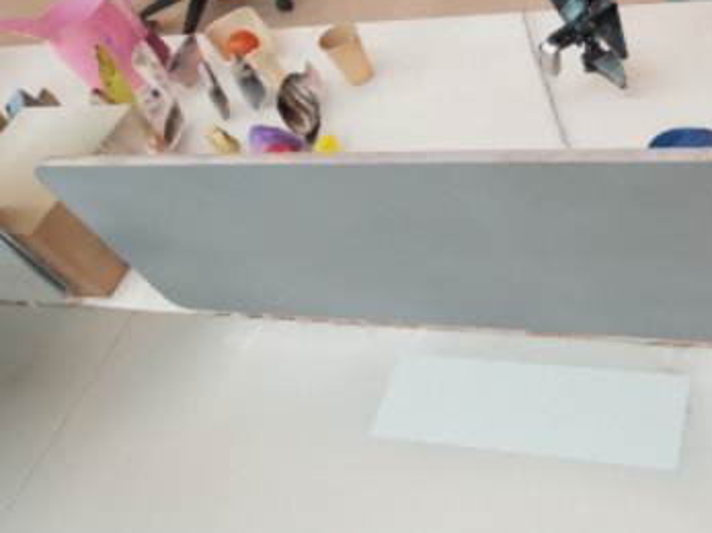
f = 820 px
sensor-to-point column 275, row 236 distance ... 1092 millimeters
greater camera distance (point column 304, row 493, point column 507, row 527) ... point column 304, row 493
closest between point column 454, row 130 and point column 284, row 529 ... point column 284, row 529
lens-to-point column 85, row 185 distance ... 1159 millimeters
lens-to-point column 347, row 173 distance ... 919 millimeters
estimated 3D distance, point column 347, row 173 to point column 275, row 236 ... 202 millimeters
straight-line distance point column 507, row 527 to point column 454, row 130 ... 698 millimeters
